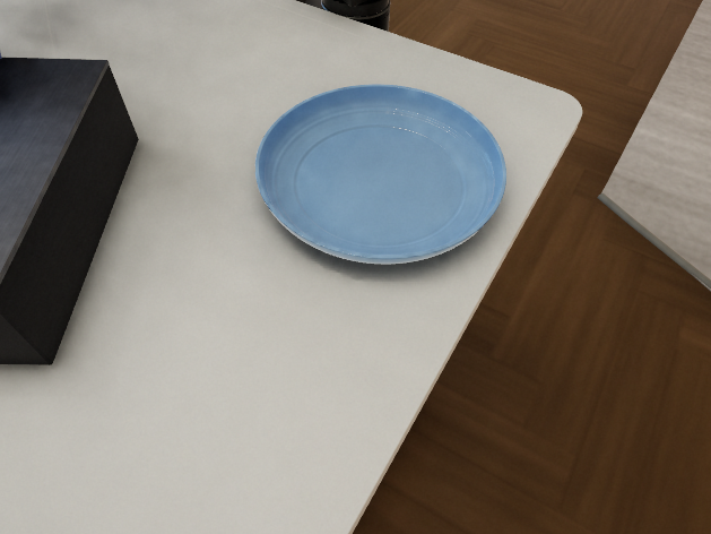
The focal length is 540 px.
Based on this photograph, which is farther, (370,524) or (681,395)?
(681,395)

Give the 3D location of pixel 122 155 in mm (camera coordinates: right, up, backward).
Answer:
(-187, 89, -444)

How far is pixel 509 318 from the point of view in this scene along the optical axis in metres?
1.255

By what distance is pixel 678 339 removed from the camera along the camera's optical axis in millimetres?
1222

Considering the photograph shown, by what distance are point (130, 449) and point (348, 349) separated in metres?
0.141

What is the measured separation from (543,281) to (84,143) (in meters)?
1.146

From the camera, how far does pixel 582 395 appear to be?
1.140 m

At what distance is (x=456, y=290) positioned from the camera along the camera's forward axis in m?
0.385

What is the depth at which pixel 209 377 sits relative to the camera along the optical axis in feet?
1.127

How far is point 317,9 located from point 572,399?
3.016 feet

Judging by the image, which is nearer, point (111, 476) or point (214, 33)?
point (111, 476)

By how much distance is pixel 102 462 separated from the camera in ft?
1.023

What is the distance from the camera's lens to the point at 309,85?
52.8cm

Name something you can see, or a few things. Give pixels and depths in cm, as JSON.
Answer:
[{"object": "blue plate", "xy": [415, 195], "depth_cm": 43.2}]

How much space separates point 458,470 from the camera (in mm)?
1047

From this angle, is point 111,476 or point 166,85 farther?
point 166,85

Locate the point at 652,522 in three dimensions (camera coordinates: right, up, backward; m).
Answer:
(0.553, -0.474, -0.989)

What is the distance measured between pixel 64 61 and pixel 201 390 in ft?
0.887
